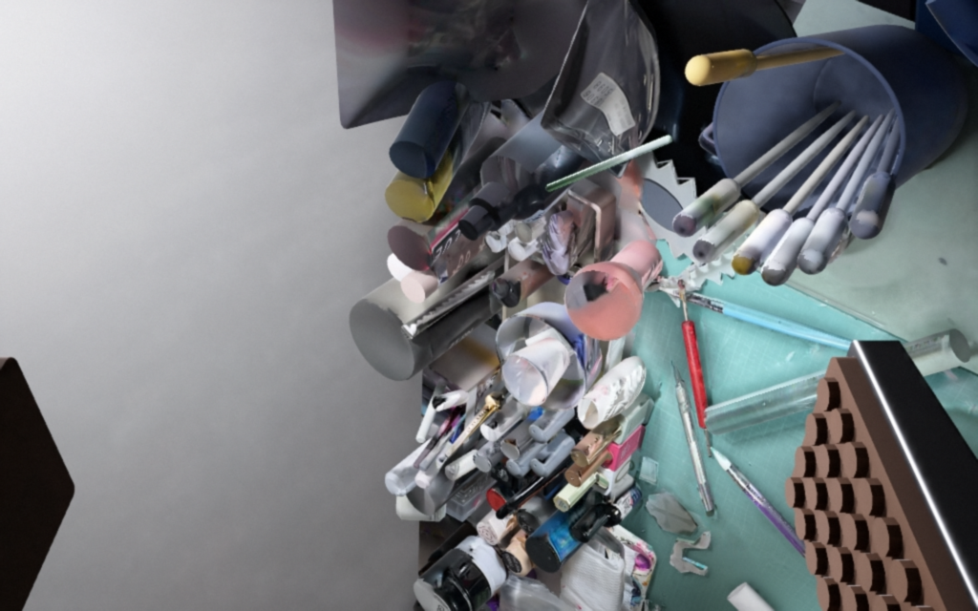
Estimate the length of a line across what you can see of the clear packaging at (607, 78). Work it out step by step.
Physical span ≈ 6.2 cm
Edge pixels: (563, 61), (658, 99)
Apparent span = √((658 − 563)² + (99 − 61)²) = 102 px
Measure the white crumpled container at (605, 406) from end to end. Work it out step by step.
Physical span ≈ 6.6 cm
Edge pixels: (582, 424), (643, 363)
Apparent span = √((643 − 582)² + (424 − 363)²) = 86 px
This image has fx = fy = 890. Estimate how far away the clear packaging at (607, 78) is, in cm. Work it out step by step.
Distance = focal length × physical span / apparent span = 890 × 6.2 / 102 = 54.1 cm
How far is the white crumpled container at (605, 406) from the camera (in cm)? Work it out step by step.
Distance = focal length × physical span / apparent span = 890 × 6.6 / 86 = 68.3 cm
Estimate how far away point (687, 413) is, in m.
0.673
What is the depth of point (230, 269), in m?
0.656
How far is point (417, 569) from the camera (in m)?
1.127
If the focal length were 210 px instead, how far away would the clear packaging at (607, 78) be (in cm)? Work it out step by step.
Distance = focal length × physical span / apparent span = 210 × 6.2 / 102 = 12.8 cm
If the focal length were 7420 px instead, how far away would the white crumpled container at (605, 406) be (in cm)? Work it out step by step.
Distance = focal length × physical span / apparent span = 7420 × 6.6 / 86 = 569.4 cm
